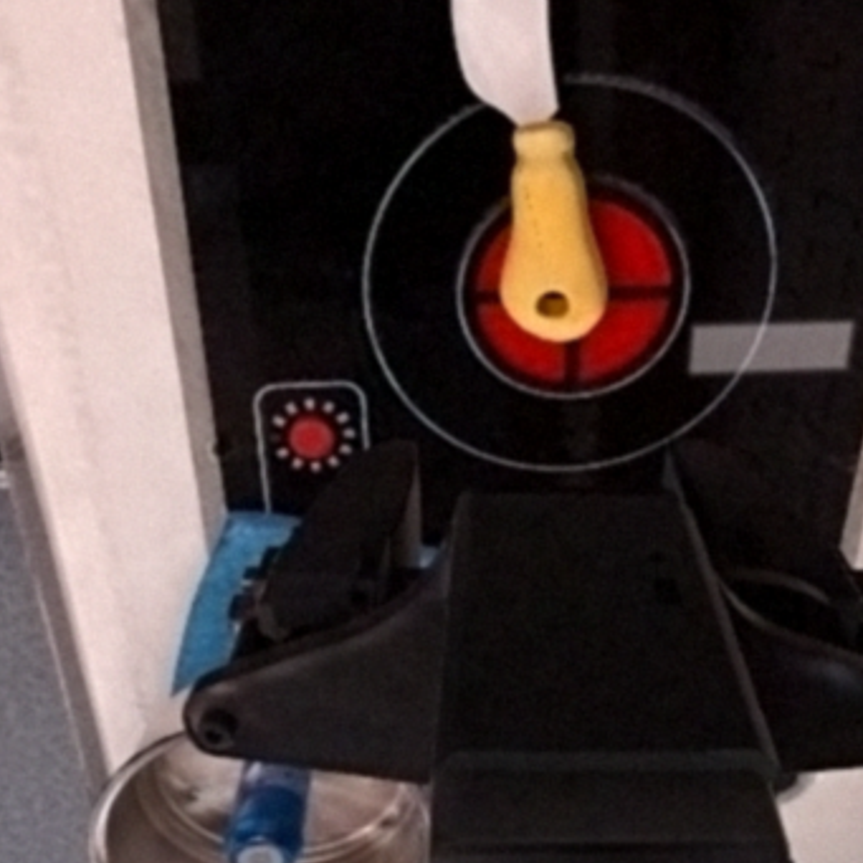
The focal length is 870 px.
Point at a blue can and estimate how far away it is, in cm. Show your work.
Position in the image: (261, 816)
Endpoints: (230, 817), (306, 828)
Apparent size = sqrt((306 - 230)**2 + (828 - 817)**2) = 77 px
Real size ~ 2.1 cm
Depth = focal length * real size / apparent size = 870 * 2.1 / 77 = 23.7 cm
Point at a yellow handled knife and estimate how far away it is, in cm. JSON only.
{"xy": [537, 256], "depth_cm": 20.4}
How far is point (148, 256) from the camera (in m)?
0.218
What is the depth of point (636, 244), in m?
0.222
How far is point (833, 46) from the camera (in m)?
0.207
